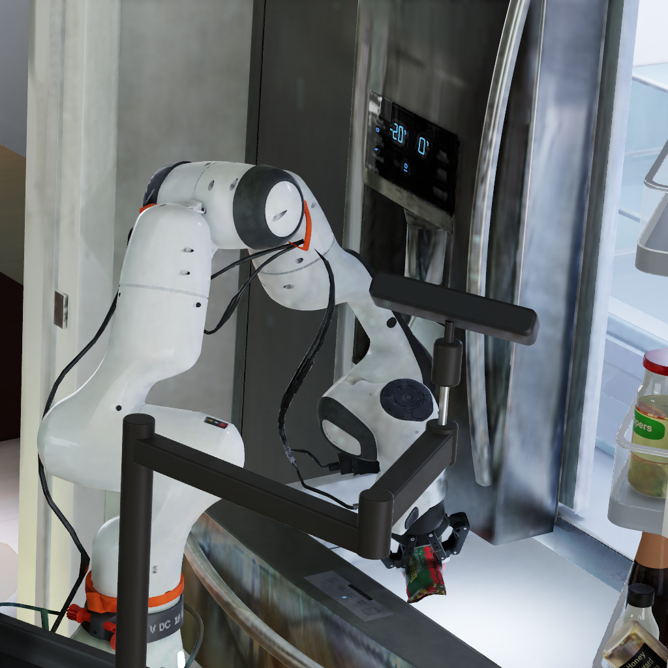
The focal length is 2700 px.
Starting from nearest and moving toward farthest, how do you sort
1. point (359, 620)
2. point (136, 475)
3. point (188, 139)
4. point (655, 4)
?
point (136, 475), point (359, 620), point (655, 4), point (188, 139)

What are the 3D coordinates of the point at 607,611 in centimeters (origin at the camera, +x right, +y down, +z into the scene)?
(39.6, 40.3, 391.4)

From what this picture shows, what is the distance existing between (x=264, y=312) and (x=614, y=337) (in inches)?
25.91

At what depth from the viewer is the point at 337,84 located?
4.074 m

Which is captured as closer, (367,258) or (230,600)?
(230,600)

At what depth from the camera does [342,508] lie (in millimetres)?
2661

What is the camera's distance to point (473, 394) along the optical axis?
3607mm

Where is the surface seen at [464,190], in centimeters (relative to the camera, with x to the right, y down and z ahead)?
(17.5, -19.4, 363.1)

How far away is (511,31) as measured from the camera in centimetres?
343.4

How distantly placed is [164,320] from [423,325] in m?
0.764

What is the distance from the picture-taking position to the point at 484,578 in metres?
3.989

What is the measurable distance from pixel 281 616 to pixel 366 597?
0.440 feet

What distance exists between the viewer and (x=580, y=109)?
351.9 cm

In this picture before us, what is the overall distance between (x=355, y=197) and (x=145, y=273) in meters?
0.710

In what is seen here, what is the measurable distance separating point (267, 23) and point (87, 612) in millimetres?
1231

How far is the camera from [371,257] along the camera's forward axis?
391.2 centimetres

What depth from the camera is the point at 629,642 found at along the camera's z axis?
3010 millimetres

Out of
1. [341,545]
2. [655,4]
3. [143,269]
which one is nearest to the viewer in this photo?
[341,545]

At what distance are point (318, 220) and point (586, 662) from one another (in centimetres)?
78.3

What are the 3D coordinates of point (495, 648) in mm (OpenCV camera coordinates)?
(226, 441, 3785)

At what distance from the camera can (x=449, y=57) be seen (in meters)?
3.619

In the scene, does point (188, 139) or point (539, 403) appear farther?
point (188, 139)
